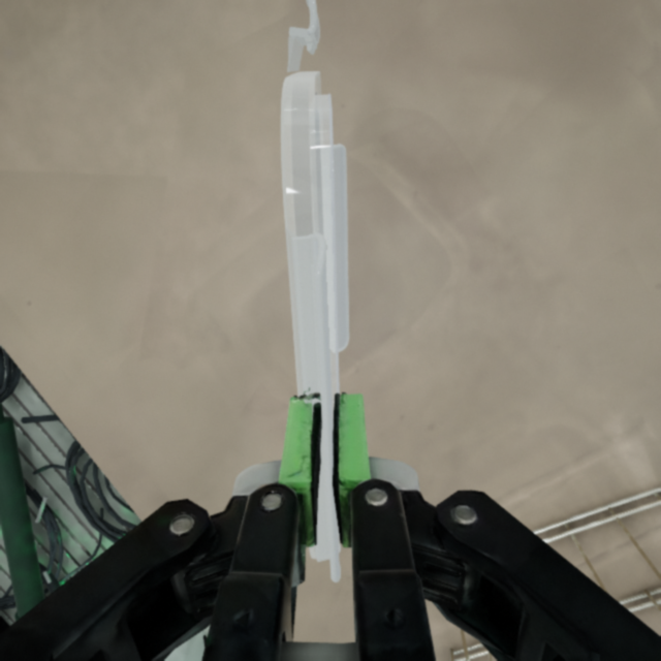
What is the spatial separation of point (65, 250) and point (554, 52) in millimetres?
426

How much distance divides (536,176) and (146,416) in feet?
1.296

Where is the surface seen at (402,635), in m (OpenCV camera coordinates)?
(0.012, 0.049, 0.080)

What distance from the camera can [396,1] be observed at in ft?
1.206

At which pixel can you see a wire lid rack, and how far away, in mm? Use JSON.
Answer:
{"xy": [634, 497], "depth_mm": 418}

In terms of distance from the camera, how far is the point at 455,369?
420 millimetres

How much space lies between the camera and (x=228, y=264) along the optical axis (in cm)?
42.7

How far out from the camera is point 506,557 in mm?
96

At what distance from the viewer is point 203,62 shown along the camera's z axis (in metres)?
0.395

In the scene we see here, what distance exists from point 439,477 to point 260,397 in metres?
0.174

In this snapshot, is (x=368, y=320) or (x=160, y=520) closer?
(x=160, y=520)

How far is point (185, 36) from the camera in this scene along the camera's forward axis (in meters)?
0.393

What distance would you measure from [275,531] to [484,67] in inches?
14.79

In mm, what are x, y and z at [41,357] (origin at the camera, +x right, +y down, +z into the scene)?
(-272, 26, 472)

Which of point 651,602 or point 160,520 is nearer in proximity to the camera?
point 160,520

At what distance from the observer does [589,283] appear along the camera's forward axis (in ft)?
1.282

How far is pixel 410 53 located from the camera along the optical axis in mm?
373

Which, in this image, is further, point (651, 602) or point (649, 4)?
point (651, 602)
